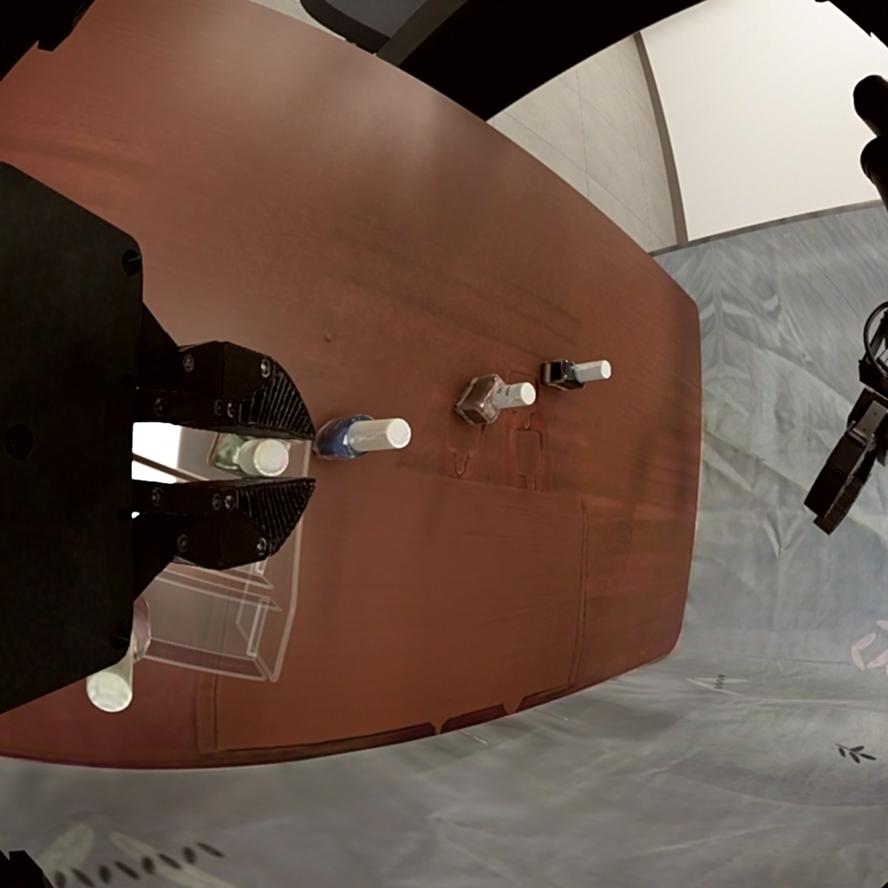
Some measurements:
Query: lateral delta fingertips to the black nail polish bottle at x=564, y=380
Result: Right: 0.148 m
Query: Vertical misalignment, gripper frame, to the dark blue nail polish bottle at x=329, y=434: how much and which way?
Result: Up: 0.016 m
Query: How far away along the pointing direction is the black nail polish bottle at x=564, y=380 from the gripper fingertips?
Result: Around 0.229 m
